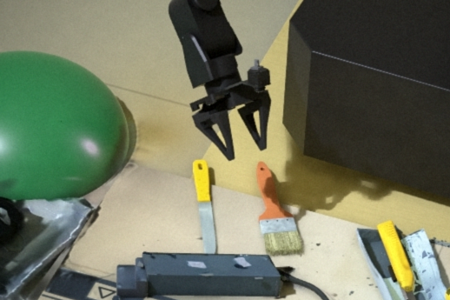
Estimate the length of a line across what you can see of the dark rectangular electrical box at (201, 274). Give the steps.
True size ≈ 27.5 cm
Edges: (116, 280), (295, 268)
Size in the image = sqrt((295 - 116)^2 + (280 - 268)^2) = 179 px
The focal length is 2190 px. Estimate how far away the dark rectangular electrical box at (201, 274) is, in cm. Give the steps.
Depth = focal length * true size / size in the image = 2190 * 27.5 / 179 = 336.5 cm
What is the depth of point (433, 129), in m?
3.399
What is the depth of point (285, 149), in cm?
359.2
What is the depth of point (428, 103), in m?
3.372
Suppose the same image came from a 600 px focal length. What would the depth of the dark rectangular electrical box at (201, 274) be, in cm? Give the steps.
Depth = focal length * true size / size in the image = 600 * 27.5 / 179 = 92.2 cm
